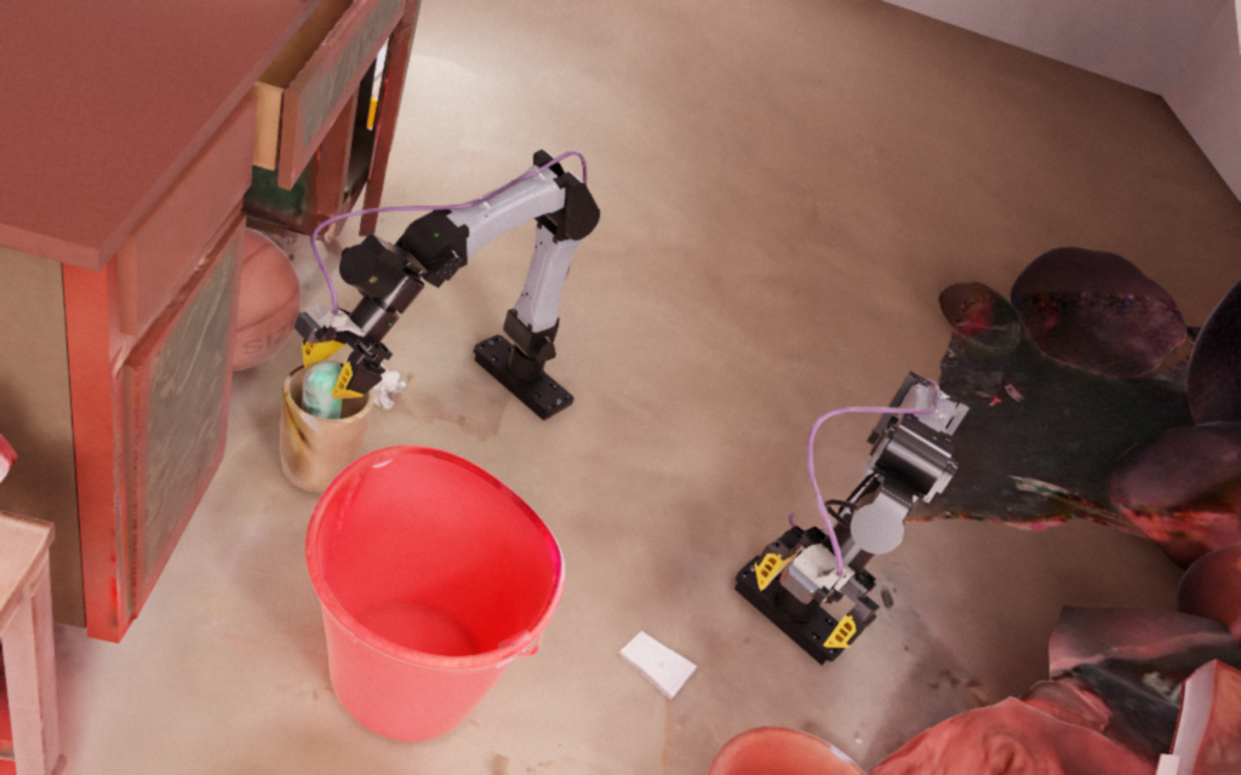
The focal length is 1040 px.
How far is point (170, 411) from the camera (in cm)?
107.0
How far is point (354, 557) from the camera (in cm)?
135.1
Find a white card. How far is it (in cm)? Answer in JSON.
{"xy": [658, 671], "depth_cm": 152.4}
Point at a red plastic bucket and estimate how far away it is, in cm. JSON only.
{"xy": [476, 557], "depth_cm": 141.5}
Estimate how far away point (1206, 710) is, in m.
1.368
